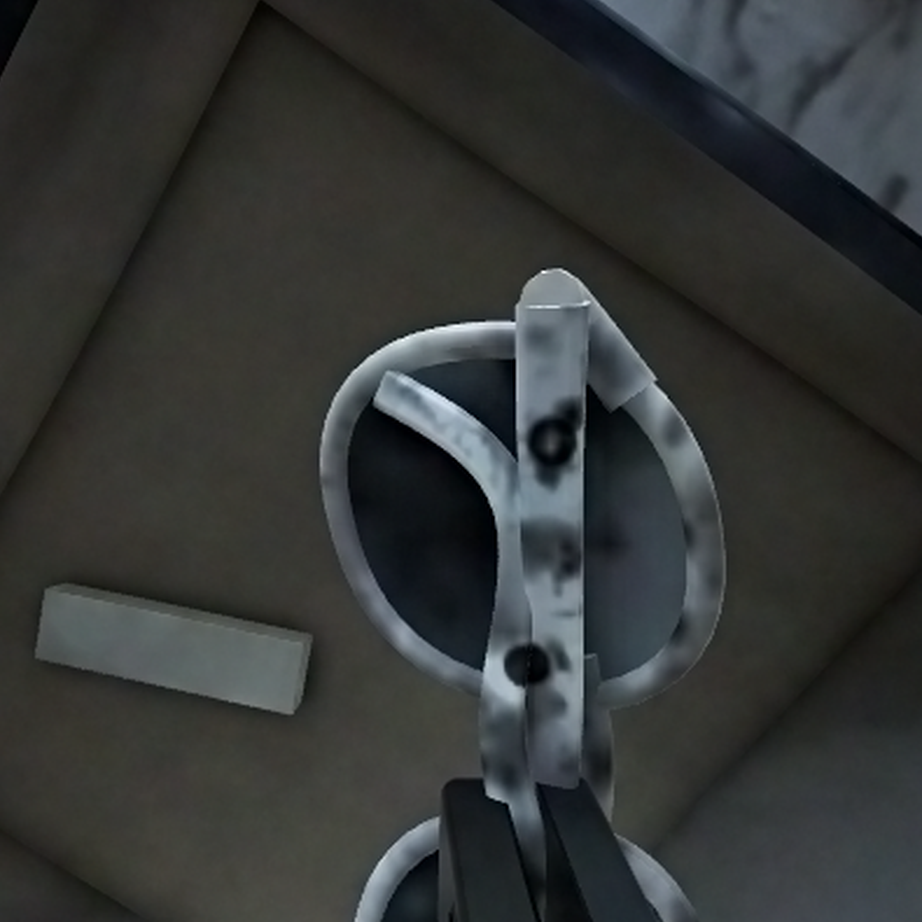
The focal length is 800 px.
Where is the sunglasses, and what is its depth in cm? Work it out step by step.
Pixel: (458, 477)
Edges: (413, 664), (716, 492)
Size in the image = √((716 − 413)² + (664 − 492)²) = 348 px
Physical size ≈ 4.4 cm
Distance from the camera = focal length × physical size ÷ size in the image = 800 × 4.4 ÷ 348 = 10.1 cm
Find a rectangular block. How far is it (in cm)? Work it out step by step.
Pixel: (71, 638)
Edges: (39, 618), (305, 675)
Size in the image = √((305 − 39)² + (675 − 618)²) = 272 px
Physical size ≈ 9.7 cm
Distance from the camera = focal length × physical size ÷ size in the image = 800 × 9.7 ÷ 272 = 28.5 cm
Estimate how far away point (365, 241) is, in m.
0.262
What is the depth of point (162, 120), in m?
0.243
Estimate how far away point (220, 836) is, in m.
0.306
